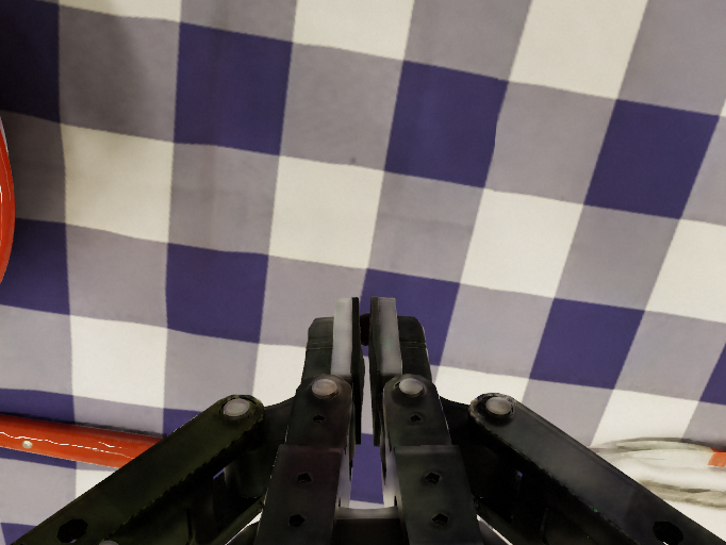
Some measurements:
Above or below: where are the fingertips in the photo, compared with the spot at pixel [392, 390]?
The fingertips appear above the spot at pixel [392, 390] in the photo.
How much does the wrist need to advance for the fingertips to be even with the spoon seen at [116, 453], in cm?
About 7.6 centimeters along the axis.
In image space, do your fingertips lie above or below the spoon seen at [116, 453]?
In the picture, the fingertips are above the spoon seen at [116, 453].
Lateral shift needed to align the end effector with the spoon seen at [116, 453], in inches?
Around 4.5 inches to the left.
